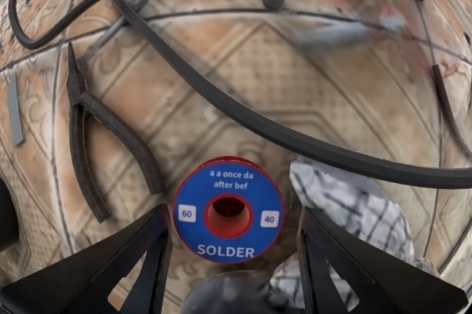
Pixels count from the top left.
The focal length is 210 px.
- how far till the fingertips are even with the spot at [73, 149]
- Around 2.0 cm to go.
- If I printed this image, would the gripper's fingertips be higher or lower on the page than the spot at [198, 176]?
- In the image, the gripper's fingertips appear lower than the spot at [198, 176].
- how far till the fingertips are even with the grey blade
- Around 4.8 cm to go.
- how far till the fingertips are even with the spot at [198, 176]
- Around 0.5 cm to go.
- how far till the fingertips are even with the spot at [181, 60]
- Around 2.5 cm to go.
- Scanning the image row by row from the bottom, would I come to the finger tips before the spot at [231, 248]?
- No.
